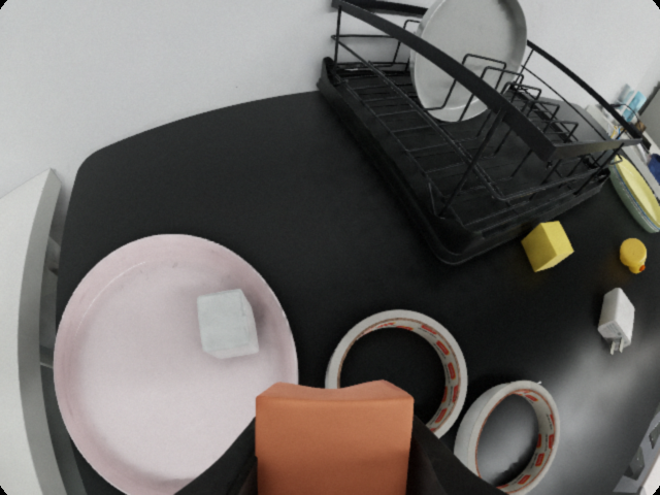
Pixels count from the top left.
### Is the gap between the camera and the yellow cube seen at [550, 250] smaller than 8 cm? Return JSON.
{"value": false}

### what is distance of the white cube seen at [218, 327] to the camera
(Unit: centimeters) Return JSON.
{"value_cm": 13.7}

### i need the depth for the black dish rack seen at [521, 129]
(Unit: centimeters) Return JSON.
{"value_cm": 11.8}

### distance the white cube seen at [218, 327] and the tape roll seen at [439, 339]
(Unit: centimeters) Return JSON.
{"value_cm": 13.7}

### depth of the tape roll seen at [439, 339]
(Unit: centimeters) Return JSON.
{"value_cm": 16.8}

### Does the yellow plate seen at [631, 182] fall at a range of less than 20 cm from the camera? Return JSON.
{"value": false}

